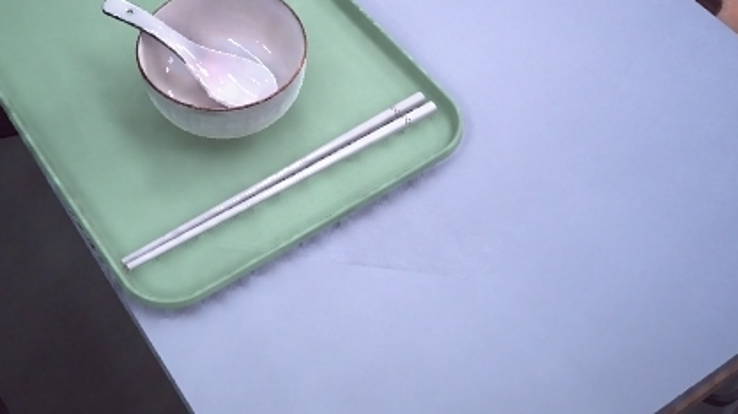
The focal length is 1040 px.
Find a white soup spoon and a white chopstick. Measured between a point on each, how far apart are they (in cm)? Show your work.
White soup spoon: pixel (248, 78), depth ≈ 75.0 cm
White chopstick: pixel (404, 103), depth ≈ 74.9 cm
Gap in the image plane ≈ 11.3 cm
Depth gap = 75.0 − 74.9 = 0.1 cm
Total distance = √(gap in the image plane² + depth gap²) = √(11.3² + 0.1²) = 11.3 cm
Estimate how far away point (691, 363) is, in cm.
63.5
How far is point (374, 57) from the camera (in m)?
0.79
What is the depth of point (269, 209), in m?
0.70
